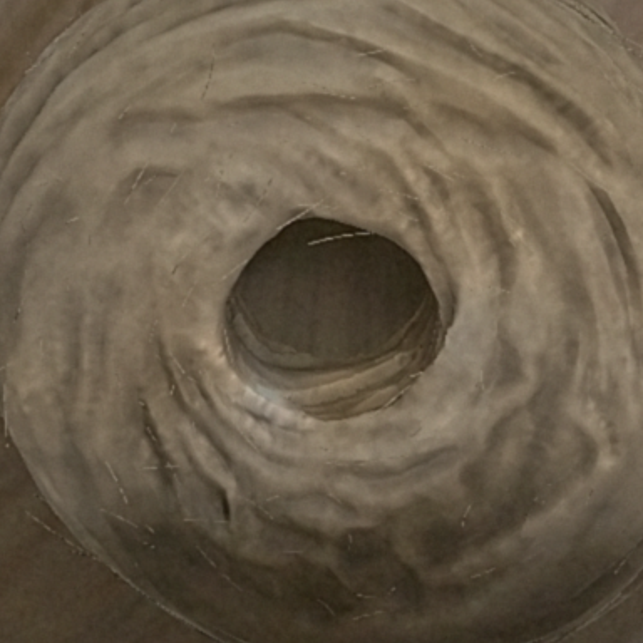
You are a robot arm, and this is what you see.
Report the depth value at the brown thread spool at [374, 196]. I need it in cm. Depth: 8.8 centimetres.
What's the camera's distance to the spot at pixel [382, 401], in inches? The spot at pixel [382, 401] sits about 4.0 inches away.
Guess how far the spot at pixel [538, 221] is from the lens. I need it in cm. 8.9 centimetres or so.
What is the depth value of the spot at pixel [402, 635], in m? Close to 0.100 metres.
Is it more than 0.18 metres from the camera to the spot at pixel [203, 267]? No.
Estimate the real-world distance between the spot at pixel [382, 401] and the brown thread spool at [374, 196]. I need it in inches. I get 0.8 inches.
